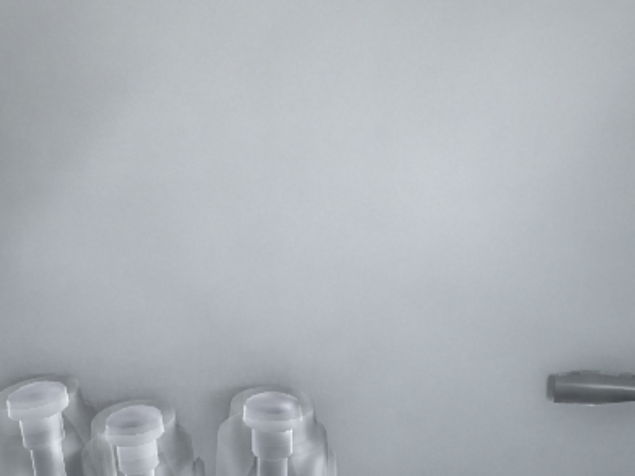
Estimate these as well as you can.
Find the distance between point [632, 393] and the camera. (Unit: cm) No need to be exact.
11cm

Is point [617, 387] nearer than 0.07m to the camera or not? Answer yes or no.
no

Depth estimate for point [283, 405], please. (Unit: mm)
94mm

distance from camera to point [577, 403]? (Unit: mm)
107mm

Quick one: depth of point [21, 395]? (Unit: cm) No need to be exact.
9cm

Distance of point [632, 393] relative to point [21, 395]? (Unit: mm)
94mm

